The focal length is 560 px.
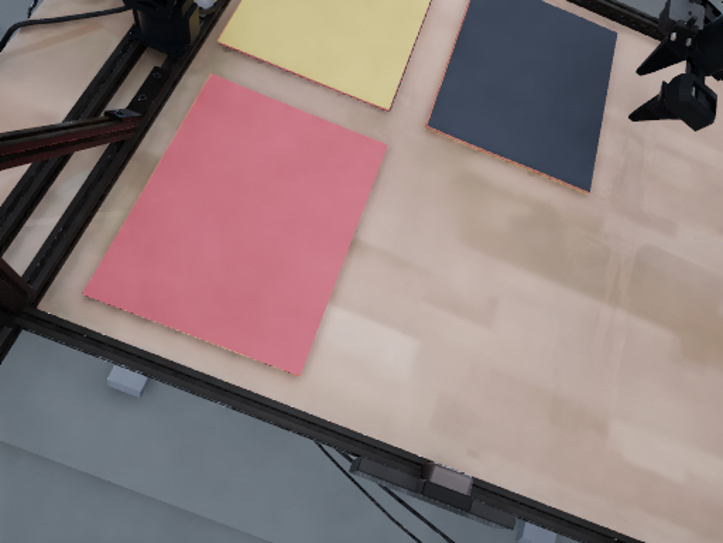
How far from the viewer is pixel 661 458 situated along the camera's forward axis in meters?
0.615

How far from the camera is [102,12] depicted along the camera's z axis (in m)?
0.661

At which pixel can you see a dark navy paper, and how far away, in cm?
[507, 67], 78.2 cm

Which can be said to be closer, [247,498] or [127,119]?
[127,119]

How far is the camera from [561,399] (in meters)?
0.617

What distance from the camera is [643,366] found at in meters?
0.653

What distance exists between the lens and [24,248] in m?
0.562

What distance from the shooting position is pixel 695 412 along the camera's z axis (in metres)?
0.644

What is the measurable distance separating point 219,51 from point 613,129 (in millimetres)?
541

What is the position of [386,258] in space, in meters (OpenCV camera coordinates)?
(0.028, -0.015, 0.639)

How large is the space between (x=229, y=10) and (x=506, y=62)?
38.0 centimetres

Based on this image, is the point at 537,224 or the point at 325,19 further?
the point at 325,19

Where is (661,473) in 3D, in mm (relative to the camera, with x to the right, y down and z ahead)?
(325, 218, 608)

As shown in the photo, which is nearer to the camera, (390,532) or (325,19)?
(325,19)

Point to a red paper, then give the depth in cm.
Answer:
(242, 266), 59.5 cm

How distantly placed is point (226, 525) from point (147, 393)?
13.43 inches

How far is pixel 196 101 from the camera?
2.163 ft

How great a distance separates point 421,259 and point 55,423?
1.000 metres

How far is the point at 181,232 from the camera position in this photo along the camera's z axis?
59.6 centimetres
